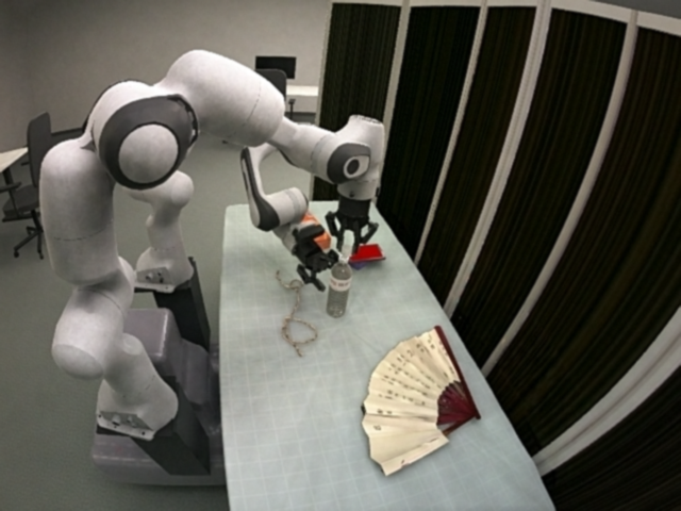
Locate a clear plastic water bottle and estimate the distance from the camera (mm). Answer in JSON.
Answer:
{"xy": [336, 302], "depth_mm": 929}

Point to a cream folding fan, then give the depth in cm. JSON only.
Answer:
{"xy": [397, 423], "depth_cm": 70.7}

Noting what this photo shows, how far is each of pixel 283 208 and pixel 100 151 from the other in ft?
2.129

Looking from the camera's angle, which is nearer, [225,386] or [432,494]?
[432,494]

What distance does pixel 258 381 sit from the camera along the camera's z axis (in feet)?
2.521

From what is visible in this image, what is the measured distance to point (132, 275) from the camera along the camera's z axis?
531mm

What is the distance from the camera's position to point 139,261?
949 millimetres

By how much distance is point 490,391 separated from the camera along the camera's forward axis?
80.5cm

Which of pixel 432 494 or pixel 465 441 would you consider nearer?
pixel 432 494

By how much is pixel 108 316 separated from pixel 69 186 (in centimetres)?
23.0

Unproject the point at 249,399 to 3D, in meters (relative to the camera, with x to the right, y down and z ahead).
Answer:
(-0.219, 0.348, 0.723)

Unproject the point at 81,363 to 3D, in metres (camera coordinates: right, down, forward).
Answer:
(-0.374, 0.156, 0.355)

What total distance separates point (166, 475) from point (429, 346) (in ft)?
3.282

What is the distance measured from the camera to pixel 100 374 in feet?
1.272

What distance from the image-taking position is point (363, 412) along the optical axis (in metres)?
0.722

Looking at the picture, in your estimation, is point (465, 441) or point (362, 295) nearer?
point (465, 441)

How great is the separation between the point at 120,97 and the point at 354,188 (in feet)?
1.655

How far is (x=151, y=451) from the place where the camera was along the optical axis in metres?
0.675

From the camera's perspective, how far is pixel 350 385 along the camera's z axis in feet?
2.603
